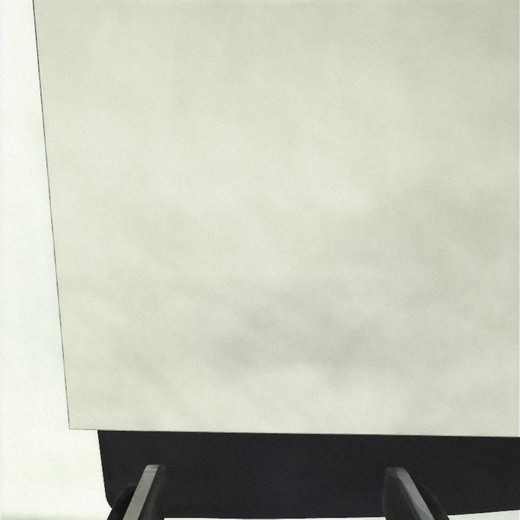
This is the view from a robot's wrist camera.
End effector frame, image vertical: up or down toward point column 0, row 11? up
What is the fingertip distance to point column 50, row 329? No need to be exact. approx. 16 centimeters
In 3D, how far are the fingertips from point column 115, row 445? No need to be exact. approx. 13 centimeters
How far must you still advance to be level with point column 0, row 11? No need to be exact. approx. 7 centimeters
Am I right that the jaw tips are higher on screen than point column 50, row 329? no
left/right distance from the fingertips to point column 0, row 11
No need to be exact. left 15 centimeters
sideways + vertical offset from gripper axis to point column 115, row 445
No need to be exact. left 11 centimeters, down 5 centimeters
